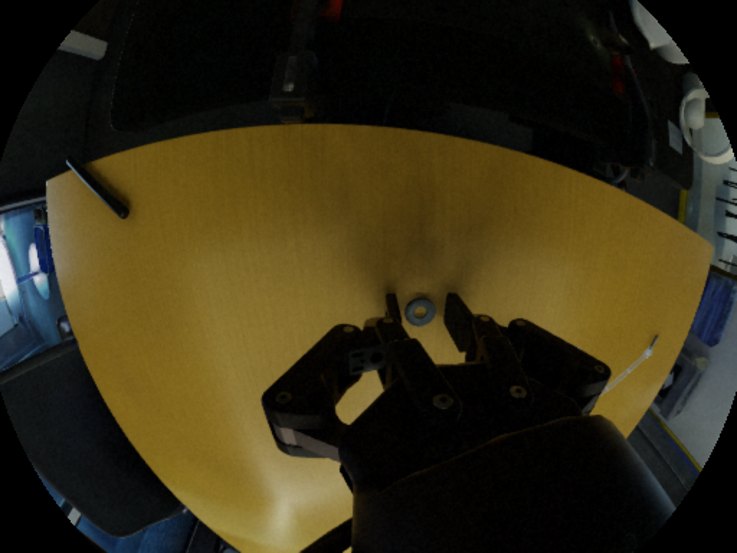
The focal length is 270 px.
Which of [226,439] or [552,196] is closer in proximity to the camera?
[552,196]

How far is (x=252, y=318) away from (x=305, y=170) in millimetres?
105

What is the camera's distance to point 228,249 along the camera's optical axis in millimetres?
156

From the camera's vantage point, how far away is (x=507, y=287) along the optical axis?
165mm

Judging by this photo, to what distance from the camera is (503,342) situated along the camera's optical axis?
95mm

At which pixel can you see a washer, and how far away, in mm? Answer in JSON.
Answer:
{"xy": [429, 307], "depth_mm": 166}

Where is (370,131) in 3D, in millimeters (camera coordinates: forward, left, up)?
(134, -1, 81)

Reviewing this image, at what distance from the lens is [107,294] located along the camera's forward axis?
16.7 cm

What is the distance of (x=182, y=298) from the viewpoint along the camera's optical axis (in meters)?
0.167

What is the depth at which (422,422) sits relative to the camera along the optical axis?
6.7 centimetres

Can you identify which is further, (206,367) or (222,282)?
(206,367)

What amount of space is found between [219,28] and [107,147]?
72.43 inches

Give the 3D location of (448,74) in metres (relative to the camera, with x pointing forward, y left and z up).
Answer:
(0.119, -0.047, 0.118)

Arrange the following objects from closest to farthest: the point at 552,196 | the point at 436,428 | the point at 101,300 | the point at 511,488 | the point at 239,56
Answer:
the point at 511,488
the point at 436,428
the point at 239,56
the point at 552,196
the point at 101,300

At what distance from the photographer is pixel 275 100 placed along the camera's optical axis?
95 mm

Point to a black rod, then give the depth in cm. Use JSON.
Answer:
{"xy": [120, 208], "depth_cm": 13.4}

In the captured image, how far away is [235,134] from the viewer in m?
0.132

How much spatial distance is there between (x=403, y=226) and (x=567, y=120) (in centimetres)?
14.2

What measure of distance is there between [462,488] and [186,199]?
0.197 meters
